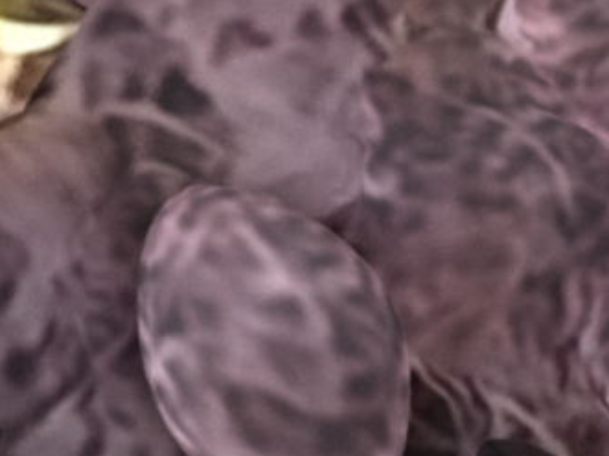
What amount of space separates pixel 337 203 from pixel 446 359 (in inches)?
1.01

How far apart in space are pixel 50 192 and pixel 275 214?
0.105ft

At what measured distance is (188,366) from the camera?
0.136 metres

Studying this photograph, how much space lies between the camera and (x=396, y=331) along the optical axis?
5.44 inches

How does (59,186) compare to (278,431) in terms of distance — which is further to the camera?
(59,186)

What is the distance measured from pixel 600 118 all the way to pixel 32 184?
8.6cm

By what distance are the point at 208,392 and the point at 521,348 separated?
0.047 metres

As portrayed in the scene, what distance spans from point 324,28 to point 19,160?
1.94 inches

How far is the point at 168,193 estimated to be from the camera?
0.154 m

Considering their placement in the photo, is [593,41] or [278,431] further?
[593,41]

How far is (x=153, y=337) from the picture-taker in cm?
13.9

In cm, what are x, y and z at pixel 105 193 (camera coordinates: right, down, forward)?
(-2.8, -0.5, 15.2)

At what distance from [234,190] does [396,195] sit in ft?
0.074

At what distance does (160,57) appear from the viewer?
0.540 feet

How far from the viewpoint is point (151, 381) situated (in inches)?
5.35

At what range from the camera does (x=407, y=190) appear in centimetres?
15.4

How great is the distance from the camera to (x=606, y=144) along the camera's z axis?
0.163 m

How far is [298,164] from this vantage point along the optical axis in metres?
0.149

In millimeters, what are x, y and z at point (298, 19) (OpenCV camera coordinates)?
(-1, -31, 162)

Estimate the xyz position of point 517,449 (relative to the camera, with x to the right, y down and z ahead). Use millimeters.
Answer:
(20, 20, 105)

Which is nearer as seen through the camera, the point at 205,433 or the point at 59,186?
the point at 205,433
